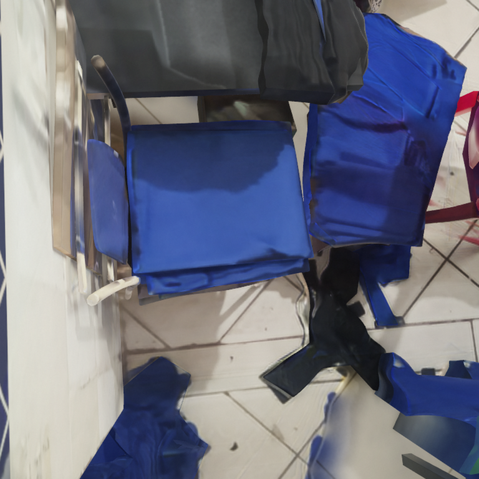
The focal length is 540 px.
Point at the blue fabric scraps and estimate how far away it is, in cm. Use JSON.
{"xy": [376, 266], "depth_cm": 174.3}
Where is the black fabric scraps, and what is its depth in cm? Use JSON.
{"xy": [342, 336], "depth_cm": 168.2}
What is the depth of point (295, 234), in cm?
111.7
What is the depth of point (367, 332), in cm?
168.3
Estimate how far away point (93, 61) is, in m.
0.874
